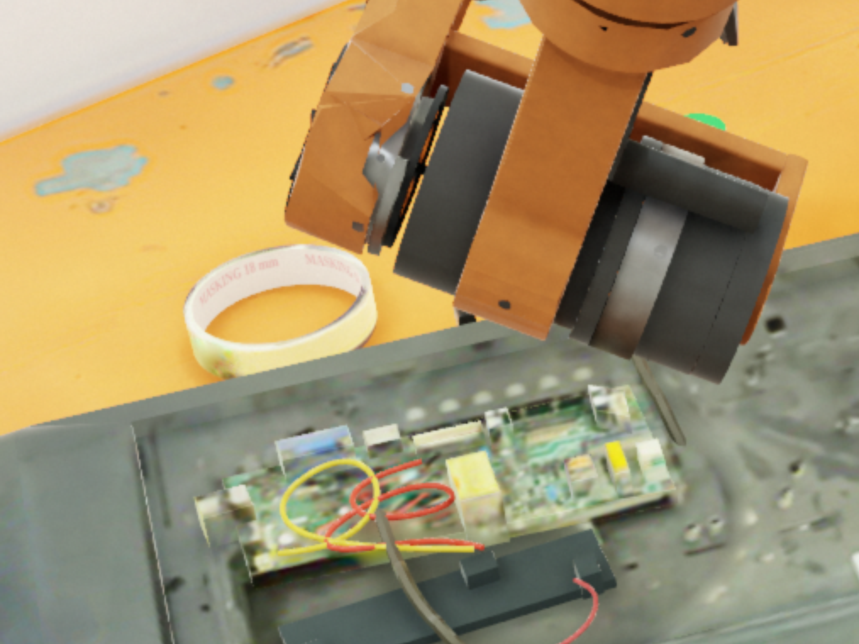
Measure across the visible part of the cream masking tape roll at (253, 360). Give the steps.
Physical span ≈ 8.9 cm
Edge pixels: (186, 328), (370, 285)
Span in the image = √((370 - 186)² + (328 - 285)²) = 189 px
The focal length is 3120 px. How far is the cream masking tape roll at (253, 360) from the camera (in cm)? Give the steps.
Distance = focal length · physical span / span in the image = 3120 · 8.9 / 189 = 146.9 cm
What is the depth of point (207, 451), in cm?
136.0
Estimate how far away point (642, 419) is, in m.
1.32
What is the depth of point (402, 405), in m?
1.37
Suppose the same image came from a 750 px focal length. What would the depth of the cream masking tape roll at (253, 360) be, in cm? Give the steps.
Distance = focal length · physical span / span in the image = 750 · 8.9 / 189 = 35.3 cm
